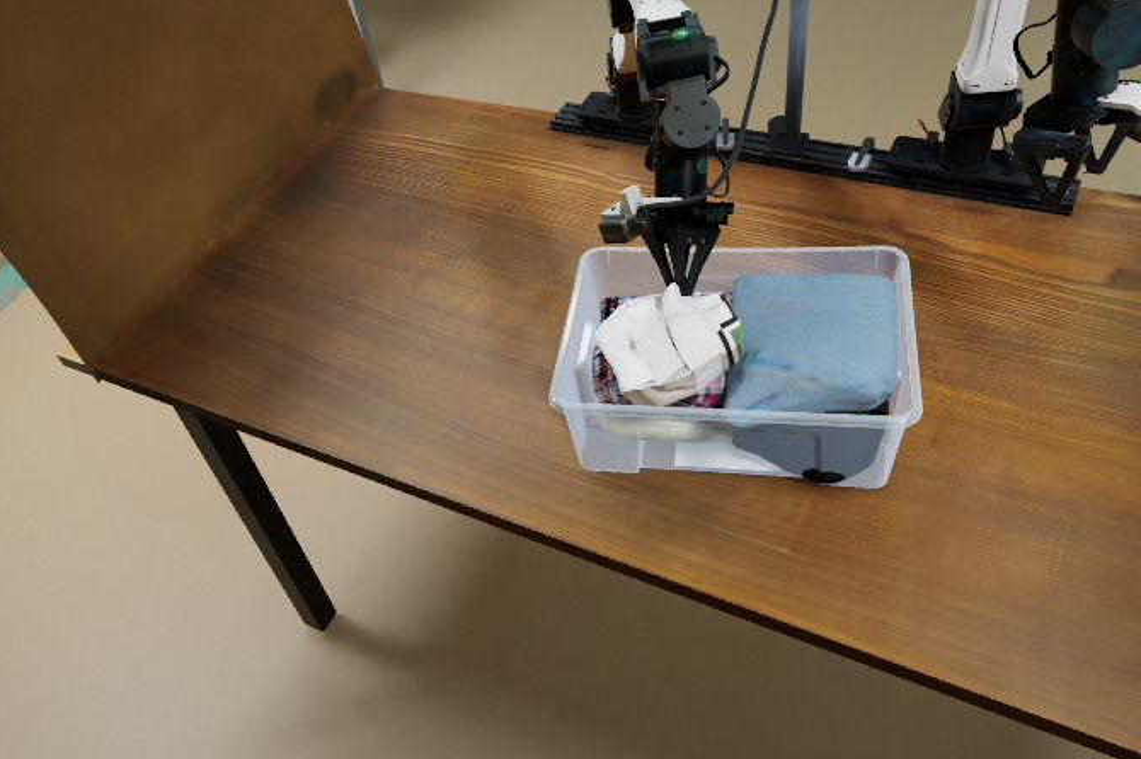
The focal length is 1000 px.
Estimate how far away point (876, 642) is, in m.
1.00
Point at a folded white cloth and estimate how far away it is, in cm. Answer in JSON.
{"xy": [661, 363], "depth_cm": 110.3}
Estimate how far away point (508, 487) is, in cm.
121.4
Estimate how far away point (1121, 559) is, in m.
1.01
